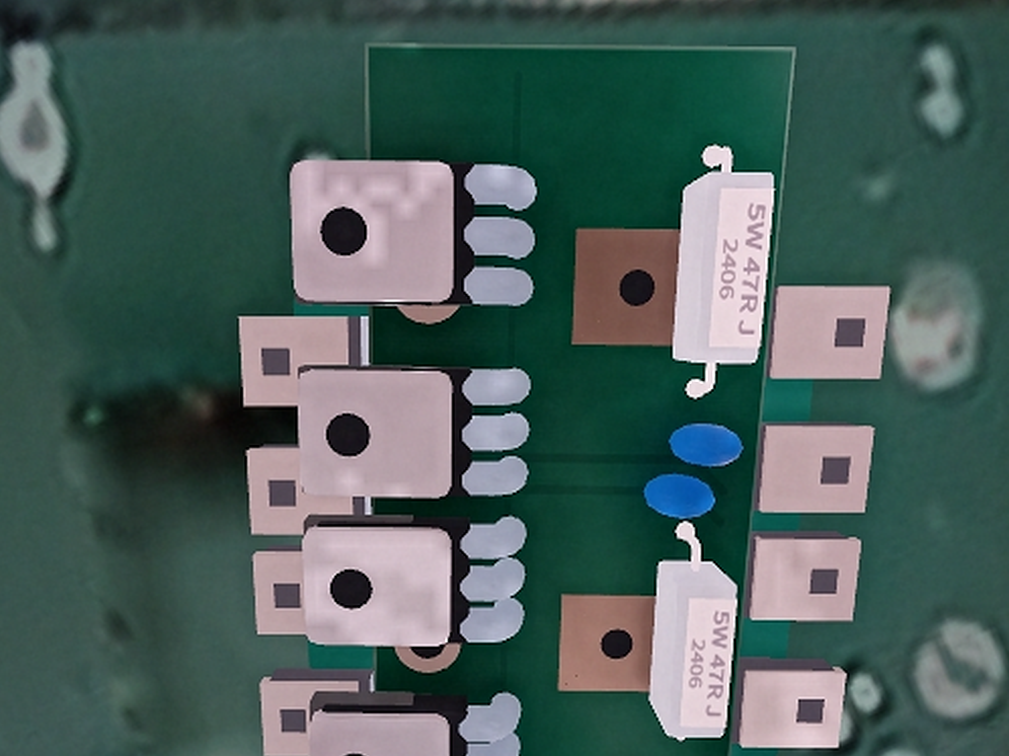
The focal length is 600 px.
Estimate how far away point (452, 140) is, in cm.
6.8
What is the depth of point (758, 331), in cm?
6.3
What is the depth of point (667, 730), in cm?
7.1
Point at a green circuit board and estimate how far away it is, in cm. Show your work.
Position in the image: (497, 730)
Opposite edges: (300, 475), (755, 479)
Span in the image = √((755 − 300)² + (479 − 475)²) = 455 px
Real span ≈ 5.5 cm
Distance from the camera = focal length × real span / span in the image = 600 × 5.5 / 455 = 7.3 cm
